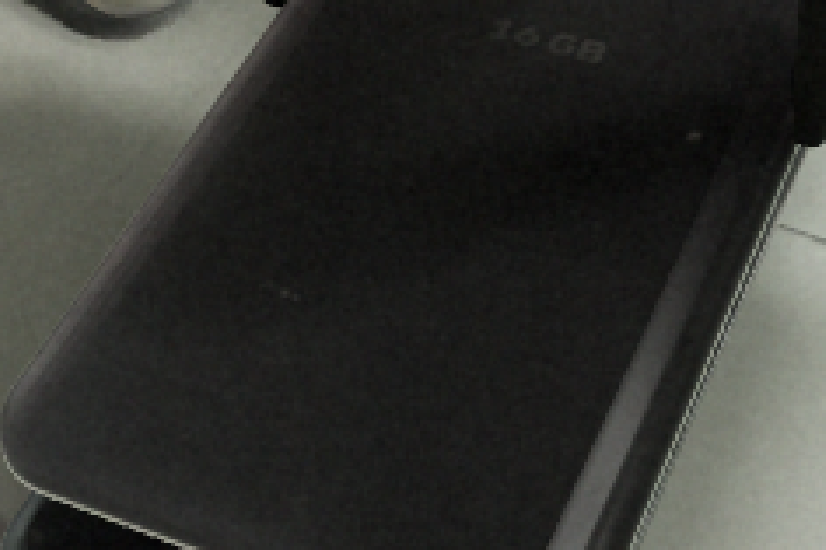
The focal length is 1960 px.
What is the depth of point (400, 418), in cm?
21.2
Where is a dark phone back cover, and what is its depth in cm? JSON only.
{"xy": [358, 303], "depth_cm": 22.4}
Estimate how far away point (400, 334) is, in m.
0.220
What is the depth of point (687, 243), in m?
0.227
